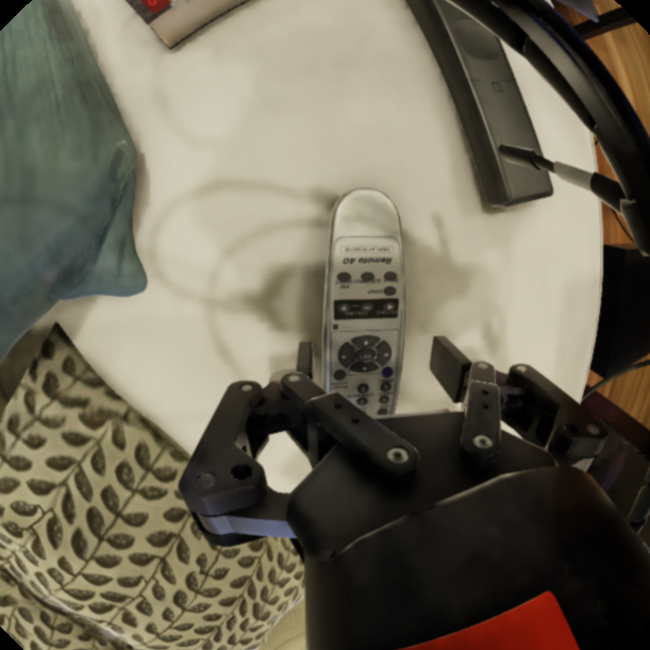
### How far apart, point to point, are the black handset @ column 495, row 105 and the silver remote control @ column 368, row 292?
Roughly 132 mm

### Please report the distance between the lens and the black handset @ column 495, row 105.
Roughly 118 mm

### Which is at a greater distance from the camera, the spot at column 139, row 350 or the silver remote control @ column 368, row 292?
The spot at column 139, row 350

